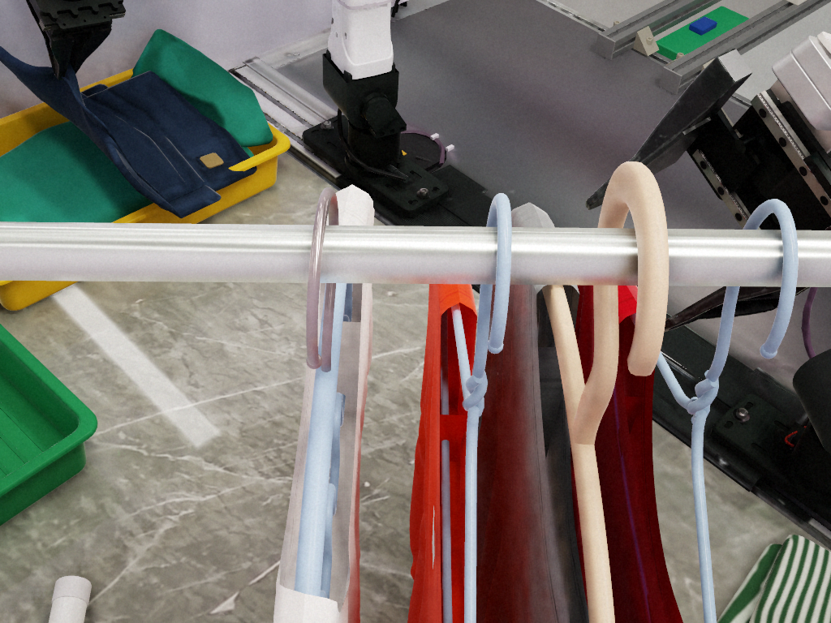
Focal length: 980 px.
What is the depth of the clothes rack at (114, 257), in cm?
28.7
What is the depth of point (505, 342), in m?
0.51
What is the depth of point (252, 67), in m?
1.34
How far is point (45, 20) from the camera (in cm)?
87.9
